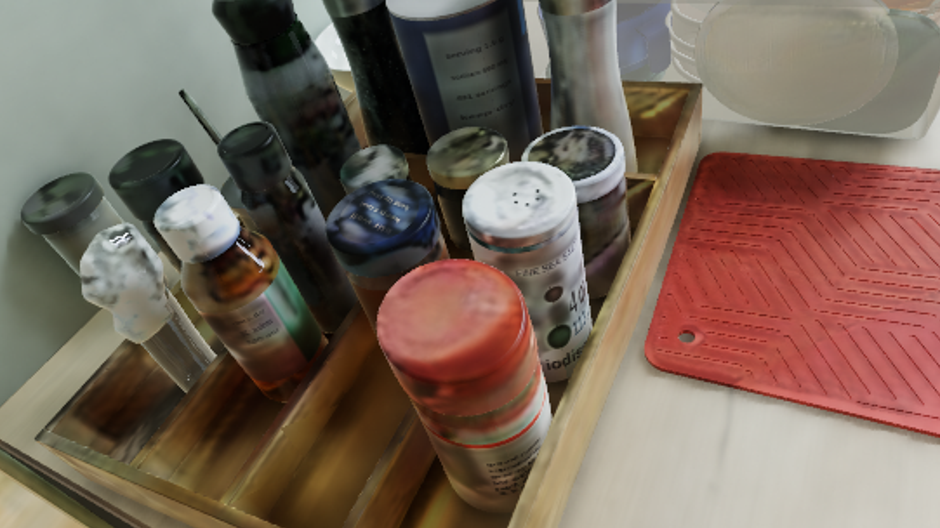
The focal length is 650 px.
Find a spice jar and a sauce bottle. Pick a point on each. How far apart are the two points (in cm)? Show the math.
Spice jar: pixel (475, 348), depth ≈ 24.1 cm
Sauce bottle: pixel (270, 337), depth ≈ 32.7 cm
Difference across the image ≈ 9.9 cm
Depth difference = 32.7 - 24.1 = 8.6 cm
Total distance = √(difference across the image² + depth difference²) = √(9.9² + 8.6²) = 13.1 cm
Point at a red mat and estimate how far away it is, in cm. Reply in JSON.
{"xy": [855, 266], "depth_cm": 36.5}
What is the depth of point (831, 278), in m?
0.362
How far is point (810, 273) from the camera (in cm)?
36.8
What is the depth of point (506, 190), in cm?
30.2
